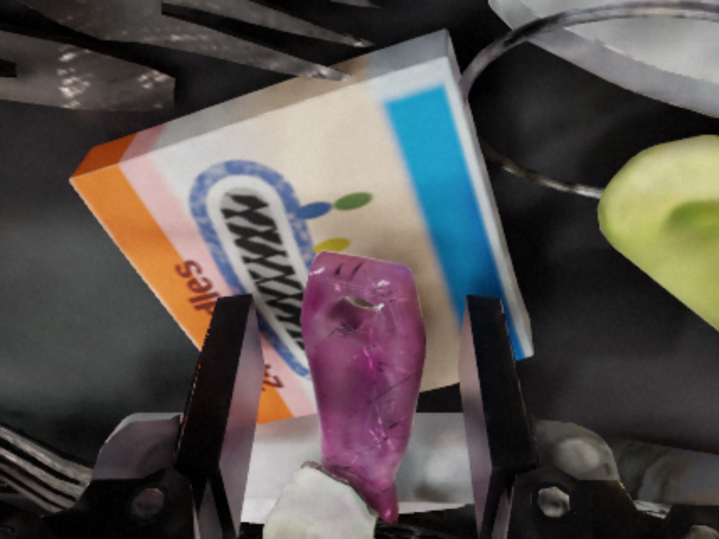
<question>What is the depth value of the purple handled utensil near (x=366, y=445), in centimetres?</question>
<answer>The purple handled utensil near (x=366, y=445) appears at a camera distance of 13.6 centimetres.</answer>
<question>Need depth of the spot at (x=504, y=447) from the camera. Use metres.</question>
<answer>The camera sees the spot at (x=504, y=447) at a depth of 0.104 metres.</answer>
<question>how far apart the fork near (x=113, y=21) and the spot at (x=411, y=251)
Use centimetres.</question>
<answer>The segment joining the fork near (x=113, y=21) and the spot at (x=411, y=251) has a length of 6.2 centimetres.</answer>
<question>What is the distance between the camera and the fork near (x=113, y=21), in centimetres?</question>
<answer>Relative to the camera, the fork near (x=113, y=21) sits at a depth of 11.5 centimetres.</answer>
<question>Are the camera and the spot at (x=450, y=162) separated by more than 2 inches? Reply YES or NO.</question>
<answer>YES</answer>
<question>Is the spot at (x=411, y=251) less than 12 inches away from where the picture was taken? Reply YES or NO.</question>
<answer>YES</answer>
